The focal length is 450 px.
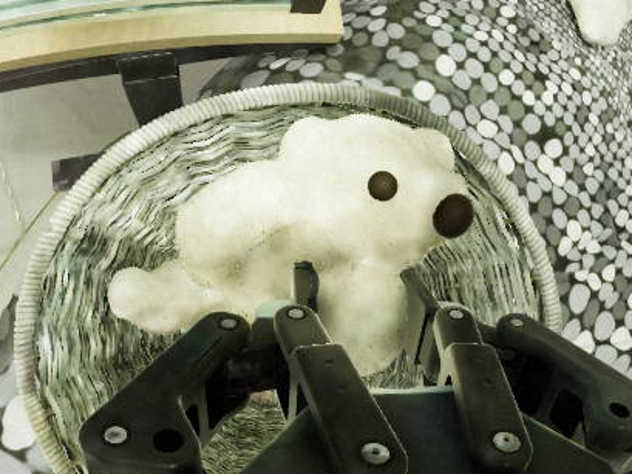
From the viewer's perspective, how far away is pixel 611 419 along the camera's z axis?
0.268ft

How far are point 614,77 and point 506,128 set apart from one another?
290mm

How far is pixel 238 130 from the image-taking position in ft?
0.755

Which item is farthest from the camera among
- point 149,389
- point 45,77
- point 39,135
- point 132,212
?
point 39,135

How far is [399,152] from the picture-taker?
14.3 centimetres

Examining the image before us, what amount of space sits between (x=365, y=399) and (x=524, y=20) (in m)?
0.710

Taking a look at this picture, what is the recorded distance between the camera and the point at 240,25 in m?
0.487

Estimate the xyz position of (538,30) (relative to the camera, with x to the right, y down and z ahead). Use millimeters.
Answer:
(355, -326, 603)

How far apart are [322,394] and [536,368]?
7.6 centimetres

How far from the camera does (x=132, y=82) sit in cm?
53.9

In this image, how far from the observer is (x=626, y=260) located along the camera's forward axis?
0.590 metres

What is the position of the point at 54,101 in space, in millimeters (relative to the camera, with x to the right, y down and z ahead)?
(-786, -412, 1160)

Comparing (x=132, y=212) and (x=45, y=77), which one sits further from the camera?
(x=45, y=77)

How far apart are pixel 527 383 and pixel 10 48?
0.587m

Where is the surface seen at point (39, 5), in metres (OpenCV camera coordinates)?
(-0.310, -0.263, 0.394)

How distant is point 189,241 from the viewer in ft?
0.521

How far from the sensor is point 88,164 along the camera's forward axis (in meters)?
0.953

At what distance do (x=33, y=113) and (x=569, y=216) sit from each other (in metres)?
1.385

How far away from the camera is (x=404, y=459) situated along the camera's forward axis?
6.9 cm

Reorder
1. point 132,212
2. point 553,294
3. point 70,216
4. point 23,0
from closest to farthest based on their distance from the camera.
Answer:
point 70,216
point 553,294
point 132,212
point 23,0

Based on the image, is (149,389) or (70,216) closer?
(149,389)

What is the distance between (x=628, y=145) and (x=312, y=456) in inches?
30.63

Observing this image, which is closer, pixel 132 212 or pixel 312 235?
pixel 312 235
